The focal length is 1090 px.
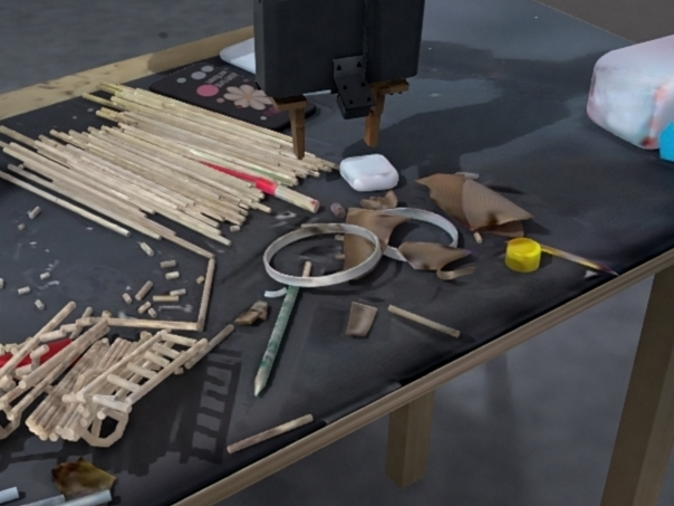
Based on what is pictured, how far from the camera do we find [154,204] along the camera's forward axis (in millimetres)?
959

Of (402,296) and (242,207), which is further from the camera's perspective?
(242,207)

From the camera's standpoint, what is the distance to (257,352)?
0.806 metres

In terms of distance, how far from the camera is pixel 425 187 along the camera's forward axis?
1.012m

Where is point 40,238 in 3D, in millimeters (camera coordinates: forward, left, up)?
(921, 255, 12)

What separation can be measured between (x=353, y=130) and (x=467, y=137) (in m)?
0.114

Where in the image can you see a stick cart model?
(68, 411)

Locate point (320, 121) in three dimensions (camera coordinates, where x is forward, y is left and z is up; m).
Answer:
(1.116, 0.017, 0.135)

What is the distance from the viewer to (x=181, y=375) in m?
0.781

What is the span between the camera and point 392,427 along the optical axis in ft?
5.274

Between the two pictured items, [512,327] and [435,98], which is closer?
[512,327]

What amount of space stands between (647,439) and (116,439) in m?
0.664

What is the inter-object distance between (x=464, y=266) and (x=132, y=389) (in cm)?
34.2

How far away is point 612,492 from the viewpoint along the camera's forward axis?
4.108 feet

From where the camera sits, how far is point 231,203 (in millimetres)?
970

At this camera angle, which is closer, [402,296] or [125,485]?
[125,485]

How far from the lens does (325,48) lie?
899 millimetres

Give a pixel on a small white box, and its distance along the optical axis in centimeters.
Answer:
[374,174], 99.5 centimeters

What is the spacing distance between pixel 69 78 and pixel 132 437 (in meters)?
0.581
